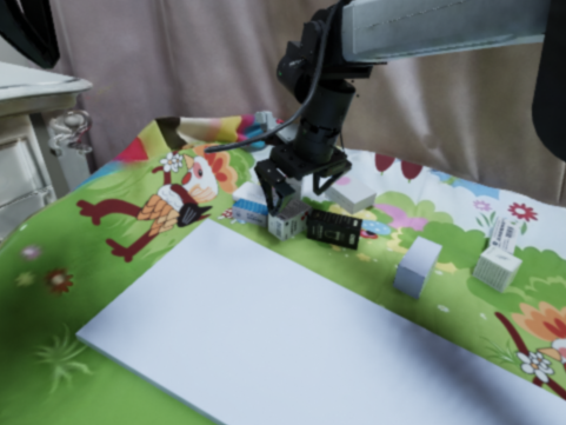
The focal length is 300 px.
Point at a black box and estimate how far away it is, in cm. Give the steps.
Location: (323, 232)
Edges: (308, 223), (359, 234)
Apparent size = sqrt((359 - 308)^2 + (234 - 223)^2) = 52 px
True size: about 8.2 cm
Depth = focal length * true size / apparent size = 300 * 8.2 / 52 = 47.3 cm
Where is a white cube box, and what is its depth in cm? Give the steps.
Location: (495, 263)
Edges: (488, 284), (504, 251)
Apparent size = sqrt((504 - 488)^2 + (284 - 251)^2) = 37 px
True size: about 5.3 cm
Depth = focal length * true size / apparent size = 300 * 5.3 / 37 = 43.0 cm
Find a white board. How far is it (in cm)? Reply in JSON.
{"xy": [278, 390], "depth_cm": 27.4}
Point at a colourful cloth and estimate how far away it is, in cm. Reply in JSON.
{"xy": [204, 132], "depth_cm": 62.0}
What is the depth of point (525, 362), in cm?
32.5
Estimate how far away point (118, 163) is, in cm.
50.7
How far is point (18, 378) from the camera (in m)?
0.28
